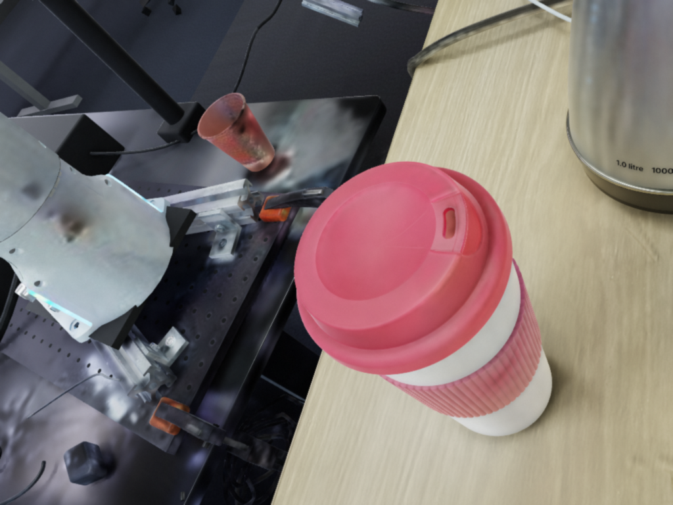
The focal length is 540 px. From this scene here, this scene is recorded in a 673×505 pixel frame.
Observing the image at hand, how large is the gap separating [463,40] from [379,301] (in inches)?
16.35

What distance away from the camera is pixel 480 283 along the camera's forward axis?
19.7cm

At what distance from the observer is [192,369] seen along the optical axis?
1.837 ft

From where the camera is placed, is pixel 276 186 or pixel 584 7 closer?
pixel 584 7

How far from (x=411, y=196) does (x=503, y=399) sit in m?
0.117

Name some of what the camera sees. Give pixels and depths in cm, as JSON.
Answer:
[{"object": "red cup lid", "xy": [440, 264], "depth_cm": 19.2}]

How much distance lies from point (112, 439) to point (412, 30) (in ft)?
5.886

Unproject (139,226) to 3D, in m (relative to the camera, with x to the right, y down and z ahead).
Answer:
(-0.210, -0.028, 0.572)

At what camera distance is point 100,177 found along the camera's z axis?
22.53 inches

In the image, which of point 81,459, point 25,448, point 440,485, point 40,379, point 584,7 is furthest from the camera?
point 40,379

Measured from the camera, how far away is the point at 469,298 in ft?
0.643

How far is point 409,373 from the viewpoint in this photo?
221 millimetres

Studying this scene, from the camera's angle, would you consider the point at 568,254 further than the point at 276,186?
No

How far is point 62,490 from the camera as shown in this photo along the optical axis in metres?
0.583

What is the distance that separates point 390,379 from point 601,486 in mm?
142

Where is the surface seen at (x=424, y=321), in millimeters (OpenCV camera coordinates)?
(32, 25, 193)

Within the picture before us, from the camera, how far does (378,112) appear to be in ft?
2.141

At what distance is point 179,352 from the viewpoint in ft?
1.899
